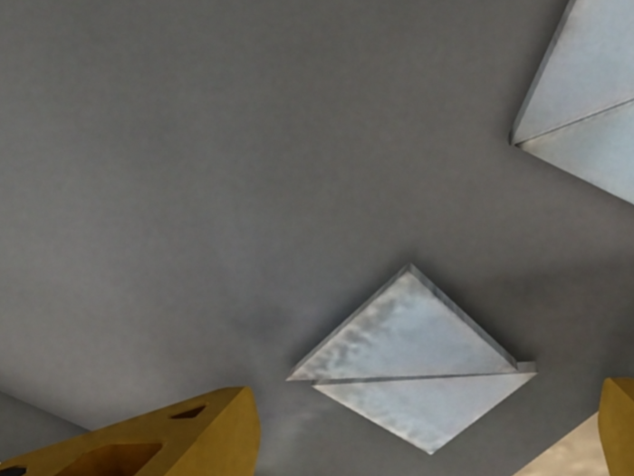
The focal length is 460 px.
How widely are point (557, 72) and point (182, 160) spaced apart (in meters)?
0.059

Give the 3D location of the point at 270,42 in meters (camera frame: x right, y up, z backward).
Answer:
(-0.006, 0.028, -0.067)

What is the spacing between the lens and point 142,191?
0.083 meters

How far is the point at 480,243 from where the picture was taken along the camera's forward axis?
7.6 centimetres

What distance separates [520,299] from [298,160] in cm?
4.7

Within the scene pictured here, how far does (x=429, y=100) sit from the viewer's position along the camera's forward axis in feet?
0.217

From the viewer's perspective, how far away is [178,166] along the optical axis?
0.079 m

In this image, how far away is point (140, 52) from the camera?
0.071m

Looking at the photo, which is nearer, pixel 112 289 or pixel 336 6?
pixel 336 6

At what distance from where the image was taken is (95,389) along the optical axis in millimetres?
108

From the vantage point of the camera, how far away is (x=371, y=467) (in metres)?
0.108

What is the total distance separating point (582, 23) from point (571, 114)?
0.041 ft

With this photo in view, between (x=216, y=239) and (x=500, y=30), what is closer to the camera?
(x=500, y=30)

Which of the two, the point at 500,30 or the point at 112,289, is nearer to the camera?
the point at 500,30

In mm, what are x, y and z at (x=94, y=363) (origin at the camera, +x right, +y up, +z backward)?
(-42, -25, -104)

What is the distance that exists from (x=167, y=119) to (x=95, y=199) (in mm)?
20

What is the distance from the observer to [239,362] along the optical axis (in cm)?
9.8

